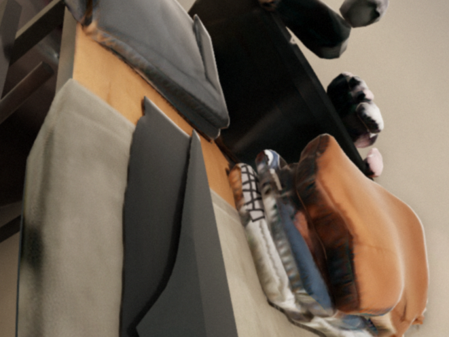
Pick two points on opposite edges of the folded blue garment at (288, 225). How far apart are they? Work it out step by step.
True span ≈ 20.2 cm
Edge pixels: (255, 162), (342, 327)
Apparent span = √((342 − 255)² + (327 − 162)²) = 187 px
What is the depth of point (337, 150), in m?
0.408
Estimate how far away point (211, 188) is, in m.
0.396
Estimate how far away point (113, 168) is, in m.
0.253
